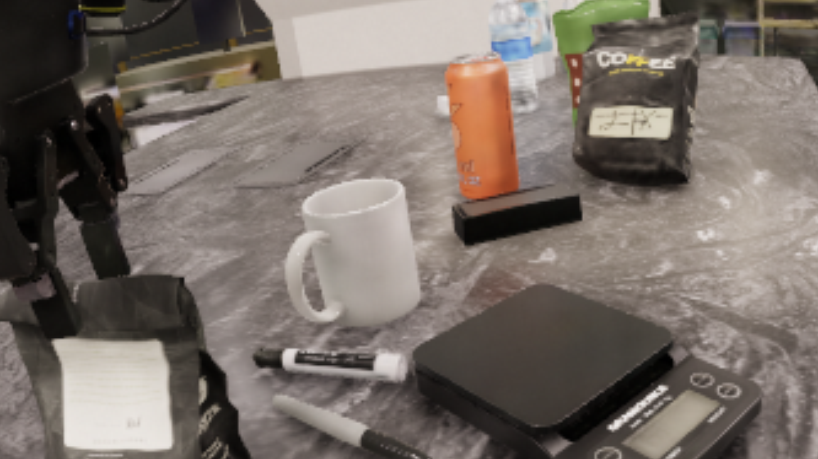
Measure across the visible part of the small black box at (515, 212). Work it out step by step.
Real span ~ 12.4 cm
Edge pixels: (454, 226), (579, 198)
Span in the image = sqrt((579 - 454)**2 + (226 - 198)**2) = 128 px
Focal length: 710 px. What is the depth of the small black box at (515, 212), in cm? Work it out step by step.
Depth = focal length * real span / span in the image = 710 * 12.4 / 128 = 68.8 cm
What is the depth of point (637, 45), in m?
0.769
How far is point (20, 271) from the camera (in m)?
0.271
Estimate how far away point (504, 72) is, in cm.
69.7
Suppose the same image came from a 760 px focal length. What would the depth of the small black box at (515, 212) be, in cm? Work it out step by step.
Depth = focal length * real span / span in the image = 760 * 12.4 / 128 = 73.6 cm
